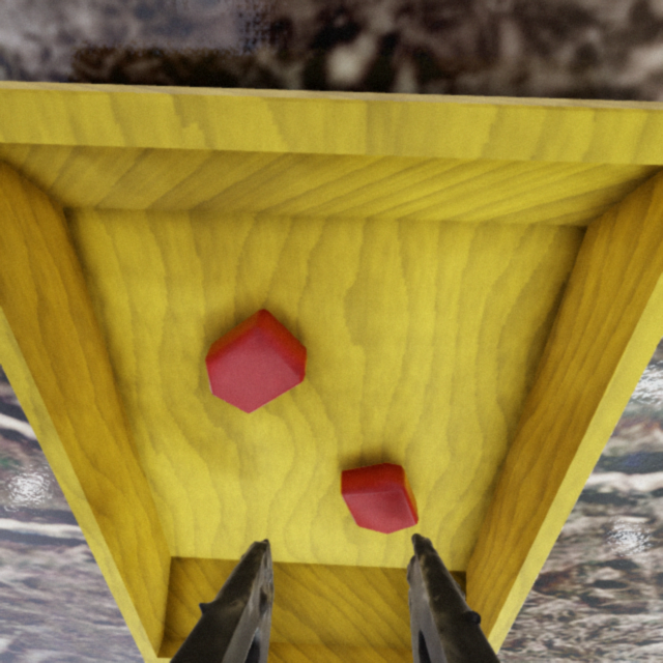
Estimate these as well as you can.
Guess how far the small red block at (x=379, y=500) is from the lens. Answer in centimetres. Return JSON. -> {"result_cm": 10.0}
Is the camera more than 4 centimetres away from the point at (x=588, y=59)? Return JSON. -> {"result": true}
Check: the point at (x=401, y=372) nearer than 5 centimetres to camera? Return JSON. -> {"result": false}
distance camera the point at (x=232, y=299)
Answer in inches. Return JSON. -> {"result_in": 3.2}
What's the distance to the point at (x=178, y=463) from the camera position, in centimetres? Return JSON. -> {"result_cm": 10.6}
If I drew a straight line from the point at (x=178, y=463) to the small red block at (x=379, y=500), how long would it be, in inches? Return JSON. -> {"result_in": 1.8}
